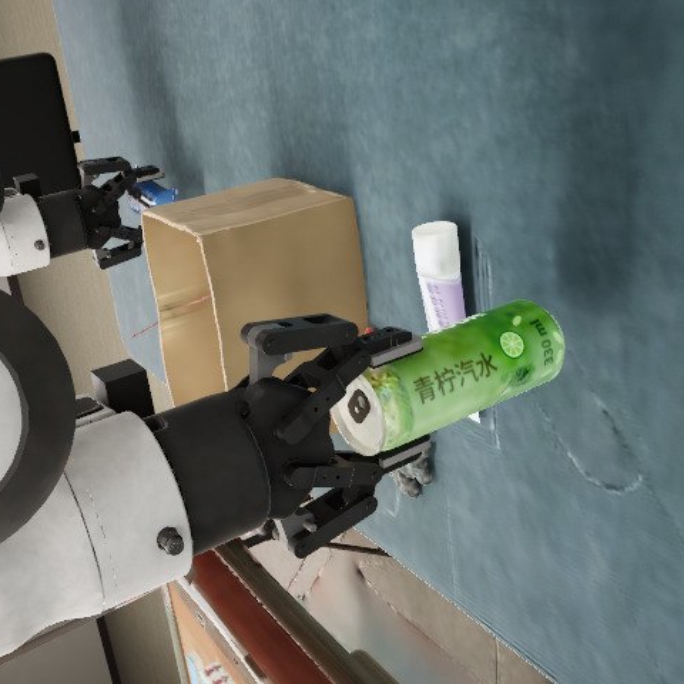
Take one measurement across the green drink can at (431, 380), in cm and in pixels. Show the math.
Real size ≈ 14.8 cm
Edge pixels: (335, 423), (558, 326)
Apparent size = √((558 - 335)² + (423 - 326)²) = 243 px
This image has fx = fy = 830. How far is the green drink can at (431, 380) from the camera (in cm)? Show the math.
Distance from the camera = focal length × real size / apparent size = 830 × 14.8 / 243 = 50.6 cm
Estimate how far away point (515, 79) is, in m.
0.538
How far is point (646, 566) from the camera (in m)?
0.560
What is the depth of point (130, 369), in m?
0.466
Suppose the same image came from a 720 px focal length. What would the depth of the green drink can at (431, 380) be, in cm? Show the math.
Distance from the camera = focal length × real size / apparent size = 720 × 14.8 / 243 = 43.9 cm
